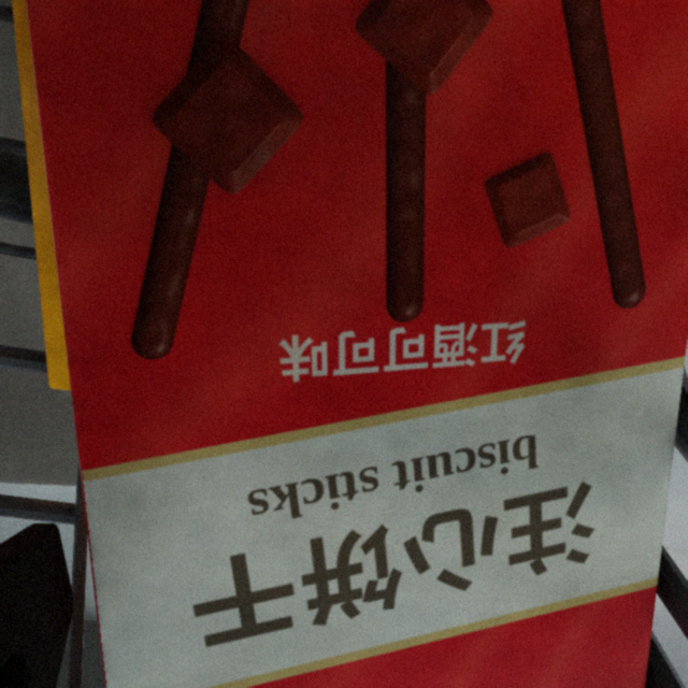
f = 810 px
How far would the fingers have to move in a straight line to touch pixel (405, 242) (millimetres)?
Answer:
40 mm
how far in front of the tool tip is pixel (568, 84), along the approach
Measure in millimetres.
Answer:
21 mm
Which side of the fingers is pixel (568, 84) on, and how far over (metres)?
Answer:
Right by 0.017 m
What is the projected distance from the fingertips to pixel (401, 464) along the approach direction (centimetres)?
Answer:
0.8 cm
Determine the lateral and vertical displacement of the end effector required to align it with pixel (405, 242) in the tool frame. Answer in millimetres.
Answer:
Left by 2 mm and up by 38 mm
